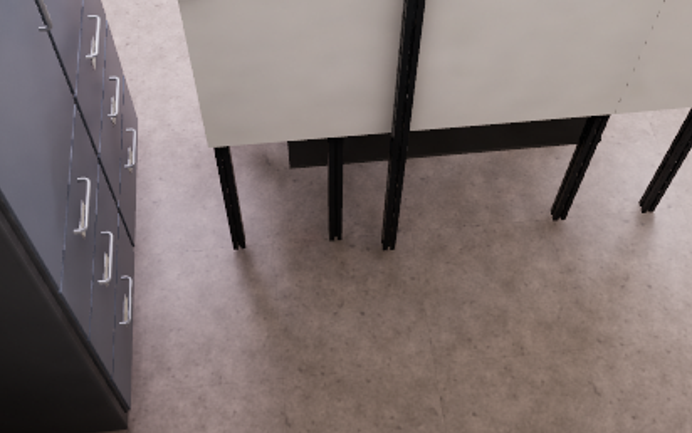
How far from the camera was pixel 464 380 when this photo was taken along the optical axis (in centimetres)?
261.9

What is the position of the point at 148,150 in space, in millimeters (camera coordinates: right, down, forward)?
(-682, -230, 3018)

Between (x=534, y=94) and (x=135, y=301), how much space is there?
53.52 inches

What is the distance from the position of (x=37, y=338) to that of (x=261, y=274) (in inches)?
37.28

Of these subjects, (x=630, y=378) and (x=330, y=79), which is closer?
(x=330, y=79)

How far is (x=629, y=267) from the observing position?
2.813 meters

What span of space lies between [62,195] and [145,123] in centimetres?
120.9

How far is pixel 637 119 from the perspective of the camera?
3.108m

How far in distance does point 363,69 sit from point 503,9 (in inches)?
14.06

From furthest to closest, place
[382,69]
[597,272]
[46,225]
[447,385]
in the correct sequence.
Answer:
[597,272] > [447,385] > [382,69] > [46,225]

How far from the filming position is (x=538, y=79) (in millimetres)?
2211

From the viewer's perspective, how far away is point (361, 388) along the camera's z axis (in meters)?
2.601

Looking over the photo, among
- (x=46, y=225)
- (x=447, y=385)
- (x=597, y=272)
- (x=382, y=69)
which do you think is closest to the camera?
(x=46, y=225)

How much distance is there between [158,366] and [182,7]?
119.6 cm

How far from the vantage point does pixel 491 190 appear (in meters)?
2.952

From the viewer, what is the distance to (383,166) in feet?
9.824

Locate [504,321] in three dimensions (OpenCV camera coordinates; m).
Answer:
(0.482, 0.317, 2.714)

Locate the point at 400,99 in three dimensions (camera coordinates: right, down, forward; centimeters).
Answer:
(13.4, -28.8, 215.6)

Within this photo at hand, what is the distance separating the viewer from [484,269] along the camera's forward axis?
280.3 centimetres

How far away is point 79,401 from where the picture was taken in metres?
2.294

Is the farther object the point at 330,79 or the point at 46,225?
the point at 330,79

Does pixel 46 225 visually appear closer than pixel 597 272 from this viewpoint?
Yes

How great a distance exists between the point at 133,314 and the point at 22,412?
48.7cm
